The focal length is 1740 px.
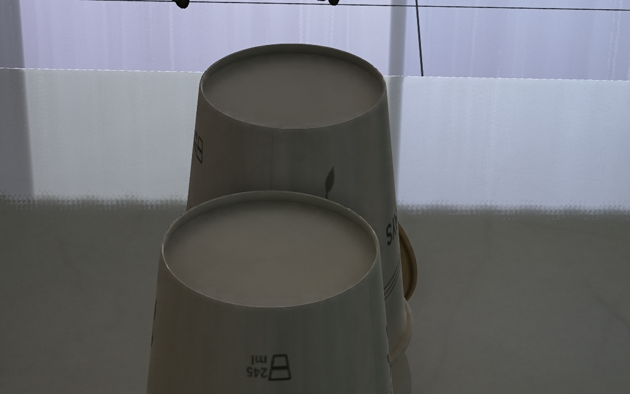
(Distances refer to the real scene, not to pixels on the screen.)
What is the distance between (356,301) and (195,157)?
0.104 meters

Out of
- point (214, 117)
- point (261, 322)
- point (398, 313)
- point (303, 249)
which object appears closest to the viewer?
point (261, 322)

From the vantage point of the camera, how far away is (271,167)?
47.2 cm

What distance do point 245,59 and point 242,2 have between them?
66.45 inches

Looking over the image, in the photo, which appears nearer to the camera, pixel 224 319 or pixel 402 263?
pixel 224 319

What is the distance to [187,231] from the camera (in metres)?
0.429

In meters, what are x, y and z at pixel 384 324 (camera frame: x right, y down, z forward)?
(0.017, 0.031, 0.423)

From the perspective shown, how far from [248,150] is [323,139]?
0.021 metres

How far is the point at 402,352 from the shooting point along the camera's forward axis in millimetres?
517

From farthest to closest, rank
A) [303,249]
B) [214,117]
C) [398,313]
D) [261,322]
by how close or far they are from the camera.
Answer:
[398,313] > [214,117] > [303,249] > [261,322]

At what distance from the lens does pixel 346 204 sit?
48.0cm

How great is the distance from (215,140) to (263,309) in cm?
9.5

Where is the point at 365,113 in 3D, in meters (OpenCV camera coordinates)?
(0.014, -0.023, 0.475)

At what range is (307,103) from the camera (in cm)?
48.7

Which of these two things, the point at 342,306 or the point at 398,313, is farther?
the point at 398,313

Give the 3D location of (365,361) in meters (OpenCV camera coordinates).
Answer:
(0.012, 0.039, 0.413)

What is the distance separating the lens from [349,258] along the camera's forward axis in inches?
16.51

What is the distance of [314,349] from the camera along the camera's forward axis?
1.317 ft

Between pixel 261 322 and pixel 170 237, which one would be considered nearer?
pixel 261 322

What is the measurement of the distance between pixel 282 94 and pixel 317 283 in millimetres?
96

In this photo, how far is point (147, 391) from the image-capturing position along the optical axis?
43.3 cm

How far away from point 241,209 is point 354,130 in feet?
0.165

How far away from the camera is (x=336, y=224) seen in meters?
0.433
